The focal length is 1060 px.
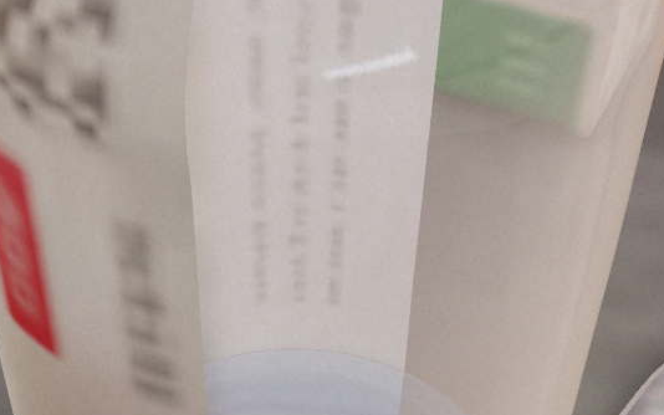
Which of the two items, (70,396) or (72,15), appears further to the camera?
(70,396)

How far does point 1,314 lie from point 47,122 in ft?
0.087

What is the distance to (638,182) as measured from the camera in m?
0.304

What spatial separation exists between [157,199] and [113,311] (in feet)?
0.038

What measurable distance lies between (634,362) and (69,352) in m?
0.198

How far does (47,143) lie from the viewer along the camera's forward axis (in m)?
0.064

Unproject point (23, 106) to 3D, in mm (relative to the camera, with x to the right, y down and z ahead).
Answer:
(-18, -6, 63)

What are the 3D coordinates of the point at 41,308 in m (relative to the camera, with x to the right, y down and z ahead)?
(-0.021, 0.007, 0.076)

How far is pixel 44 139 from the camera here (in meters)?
0.064

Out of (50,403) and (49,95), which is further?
(50,403)

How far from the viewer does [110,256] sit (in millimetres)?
68

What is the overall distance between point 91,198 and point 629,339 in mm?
212

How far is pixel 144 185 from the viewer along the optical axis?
0.207 ft

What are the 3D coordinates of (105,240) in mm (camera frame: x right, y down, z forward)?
(-14, 2, 67)

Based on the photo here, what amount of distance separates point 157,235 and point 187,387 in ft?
0.044

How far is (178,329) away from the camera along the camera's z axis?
7.0cm

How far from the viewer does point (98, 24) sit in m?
0.059

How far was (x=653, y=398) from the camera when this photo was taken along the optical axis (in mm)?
237

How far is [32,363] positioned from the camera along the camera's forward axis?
0.272 feet
